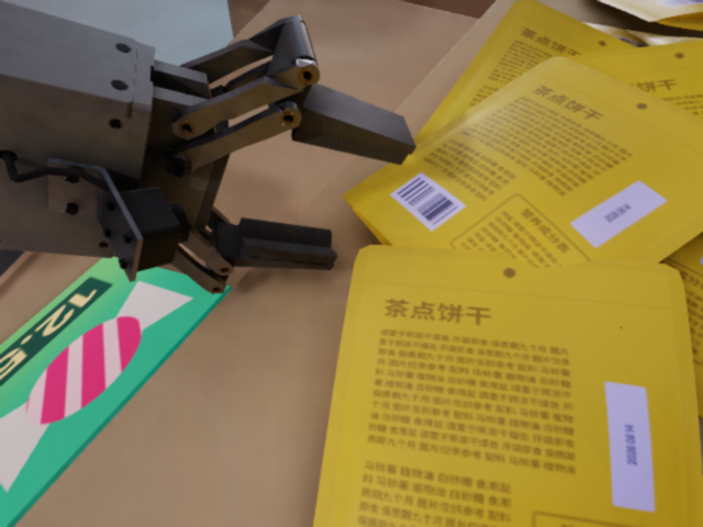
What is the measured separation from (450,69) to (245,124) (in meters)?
0.307

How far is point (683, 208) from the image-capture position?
0.232 m

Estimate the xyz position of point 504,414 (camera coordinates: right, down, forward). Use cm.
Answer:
(6.4, 6.3, 19.4)

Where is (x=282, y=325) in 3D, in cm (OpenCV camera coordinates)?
(-4.0, 3.6, 27.3)

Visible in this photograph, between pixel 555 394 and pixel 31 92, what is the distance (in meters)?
0.222

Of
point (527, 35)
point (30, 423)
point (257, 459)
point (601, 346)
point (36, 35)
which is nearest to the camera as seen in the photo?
point (36, 35)

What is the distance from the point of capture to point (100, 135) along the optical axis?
16.6cm

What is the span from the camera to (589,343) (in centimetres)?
20.8

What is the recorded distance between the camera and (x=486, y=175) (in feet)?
0.860

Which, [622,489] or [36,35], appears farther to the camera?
[622,489]

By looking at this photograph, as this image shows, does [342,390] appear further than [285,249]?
No

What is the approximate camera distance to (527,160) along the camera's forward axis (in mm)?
260

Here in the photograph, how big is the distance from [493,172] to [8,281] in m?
0.498

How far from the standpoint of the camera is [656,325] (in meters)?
0.210

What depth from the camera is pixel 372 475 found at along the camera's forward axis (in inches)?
7.55

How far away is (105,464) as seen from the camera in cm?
22.6

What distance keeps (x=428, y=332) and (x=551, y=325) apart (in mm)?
56

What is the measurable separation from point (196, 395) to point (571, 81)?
11.72 inches

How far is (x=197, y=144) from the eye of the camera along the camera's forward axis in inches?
7.22

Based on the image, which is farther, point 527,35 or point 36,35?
point 527,35

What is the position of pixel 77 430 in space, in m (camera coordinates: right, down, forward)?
(-0.182, 0.111, 0.310)

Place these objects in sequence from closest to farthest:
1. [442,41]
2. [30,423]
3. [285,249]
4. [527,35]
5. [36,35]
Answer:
1. [36,35]
2. [285,249]
3. [30,423]
4. [527,35]
5. [442,41]

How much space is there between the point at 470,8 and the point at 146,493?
1.216 metres
